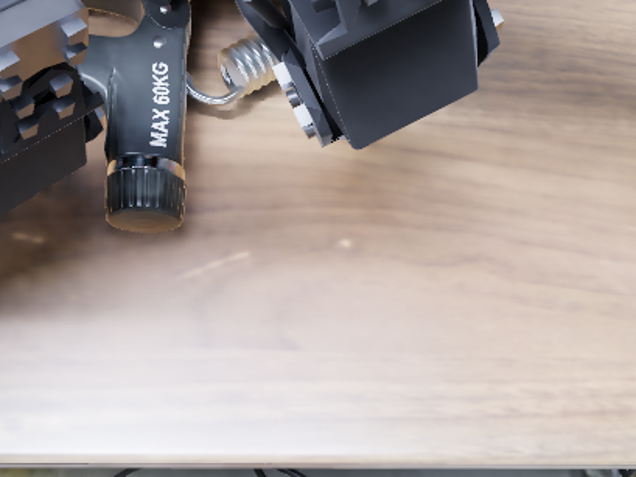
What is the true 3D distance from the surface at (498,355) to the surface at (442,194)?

About 2.1 inches.

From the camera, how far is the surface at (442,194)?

About 10.3 inches.

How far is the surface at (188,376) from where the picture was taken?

About 9.2 inches.

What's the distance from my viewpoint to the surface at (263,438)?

About 9.1 inches.

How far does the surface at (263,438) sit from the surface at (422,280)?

About 2.6 inches.

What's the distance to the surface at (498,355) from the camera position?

About 9.8 inches.

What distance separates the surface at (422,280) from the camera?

About 10.0 inches.

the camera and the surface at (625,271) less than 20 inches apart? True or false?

True.

